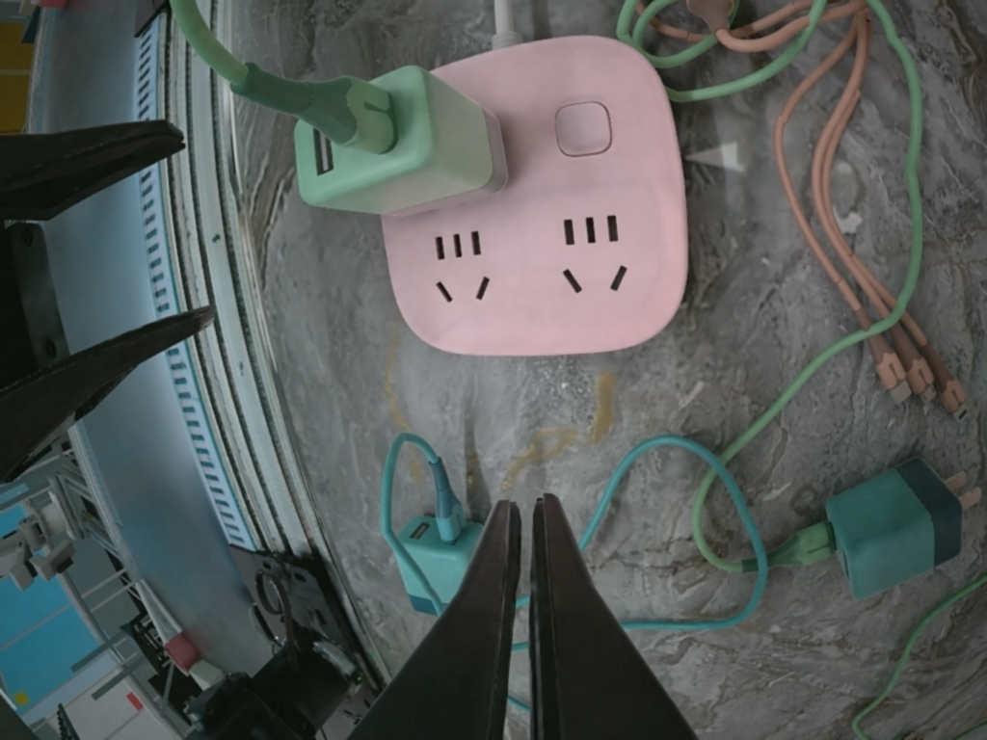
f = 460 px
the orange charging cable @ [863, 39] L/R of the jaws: right
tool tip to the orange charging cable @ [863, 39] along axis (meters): 0.07
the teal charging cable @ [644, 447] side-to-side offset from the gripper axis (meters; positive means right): 0.05
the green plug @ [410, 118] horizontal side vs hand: left
